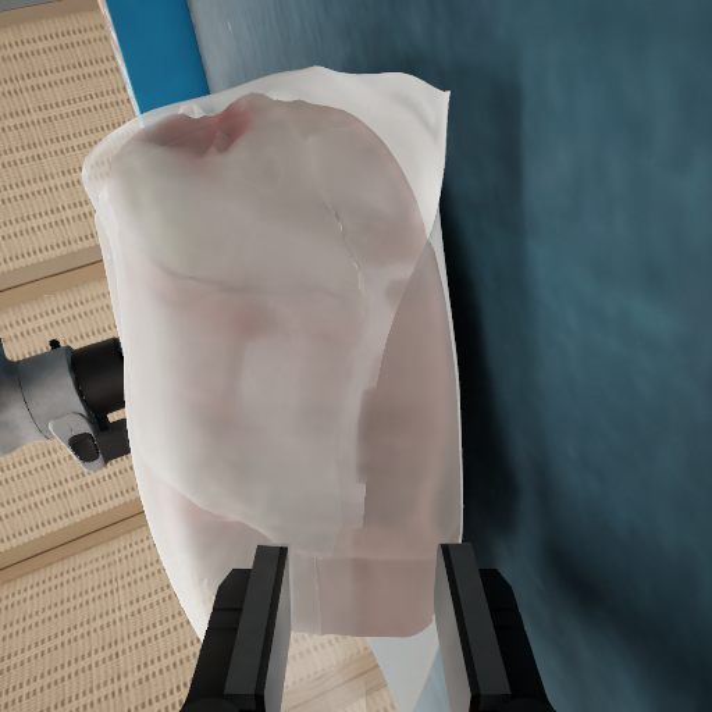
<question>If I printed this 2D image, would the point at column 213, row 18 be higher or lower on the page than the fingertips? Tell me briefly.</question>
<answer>In the 2D image, the point at column 213, row 18 appears higher than the fingertips.</answer>
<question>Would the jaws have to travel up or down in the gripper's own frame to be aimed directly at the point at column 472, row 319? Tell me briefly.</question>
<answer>The gripper should go up.</answer>
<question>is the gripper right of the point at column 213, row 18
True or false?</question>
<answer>True.</answer>
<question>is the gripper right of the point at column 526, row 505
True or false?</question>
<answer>False.</answer>
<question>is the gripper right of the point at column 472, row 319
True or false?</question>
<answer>False.</answer>
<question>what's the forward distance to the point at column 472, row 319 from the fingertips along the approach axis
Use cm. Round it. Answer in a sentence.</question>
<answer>Only counting the approach direction, the point at column 472, row 319 is forward of the fingertip plane by 3 cm.</answer>
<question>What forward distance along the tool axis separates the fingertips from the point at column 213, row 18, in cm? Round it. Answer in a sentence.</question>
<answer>The approach depth from the fingertips to the point at column 213, row 18 is about 24 cm.</answer>
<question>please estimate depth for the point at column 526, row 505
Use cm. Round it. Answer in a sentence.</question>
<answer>The estimated depth of the point at column 526, row 505 from the camera is 14 cm.</answer>
